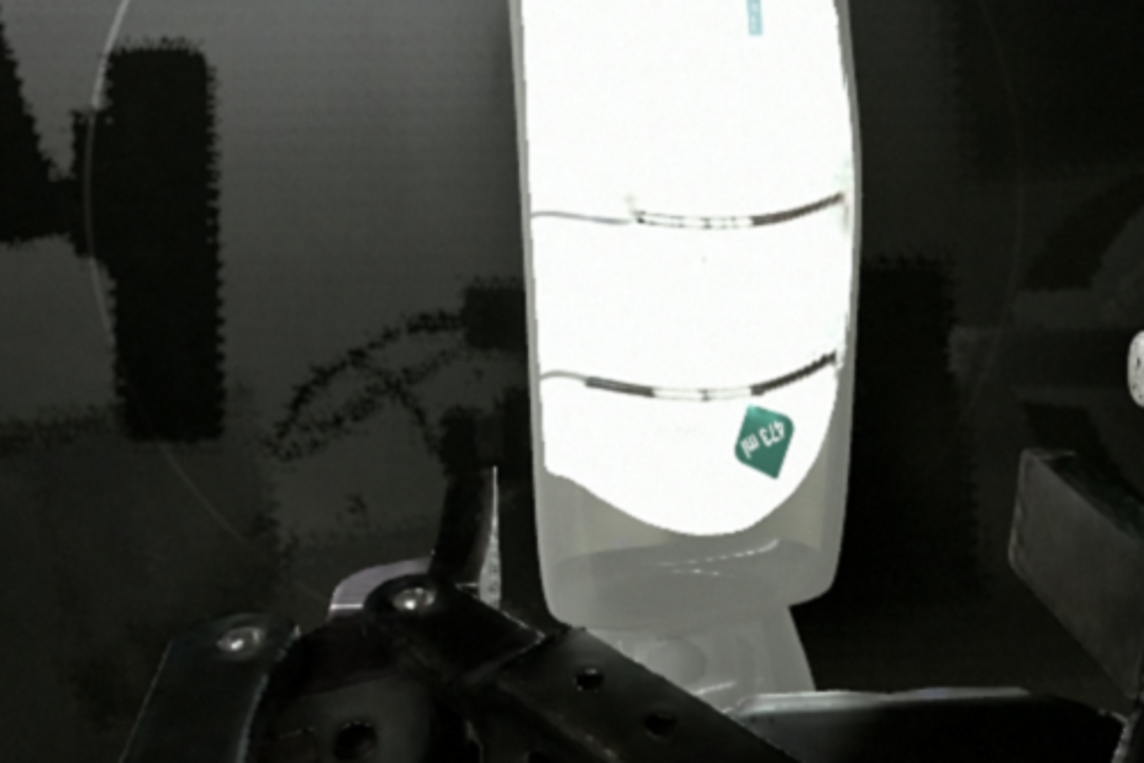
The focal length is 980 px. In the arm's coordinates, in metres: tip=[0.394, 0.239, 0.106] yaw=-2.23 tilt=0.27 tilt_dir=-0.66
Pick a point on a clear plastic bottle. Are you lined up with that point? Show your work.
Clear plastic bottle: at (710, 40)
Going straight down, the gripper lands at: (721, 464)
Offset right in the image ≈ 0.000 m
Offset up in the image ≈ 0.083 m
Image right, in the arm's axes = (cos(yaw), sin(yaw)) = (cos(-2.23), sin(-2.23)) = (-0.612, -0.790)
Image up, in the arm's axes = (-sin(yaw), cos(yaw)) = (0.790, -0.612)
Move = offset right * image right + offset up * image up = 0.000 * (-0.612, -0.790) + 0.083 * (0.790, -0.612) = (0.066, -0.051) m
Target = tip + move = (0.394, 0.239) + (0.066, -0.051) = (0.460, 0.188) m
Distance to move = sqrt(0.066^2 + (-0.051)^2) = 0.083 m
Lined up (within 0.02 m)? 0.083 >= 0.02, so no
